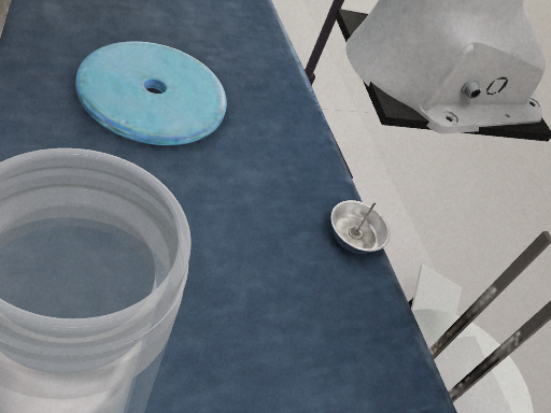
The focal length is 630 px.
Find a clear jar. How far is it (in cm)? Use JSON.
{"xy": [112, 278], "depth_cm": 22.1}
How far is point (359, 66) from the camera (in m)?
0.61
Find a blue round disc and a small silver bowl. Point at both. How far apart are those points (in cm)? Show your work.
Blue round disc: at (150, 114), depth ≈ 47.0 cm
Small silver bowl: at (354, 233), depth ≈ 46.8 cm
Difference across the image ≈ 17.7 cm
Depth difference = 47.0 - 46.8 = 0.2 cm
Straight-line distance = √(difference across the image² + depth difference²) = √(17.7² + 0.2²) = 17.7 cm
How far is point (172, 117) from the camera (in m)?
0.48
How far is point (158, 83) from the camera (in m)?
0.50
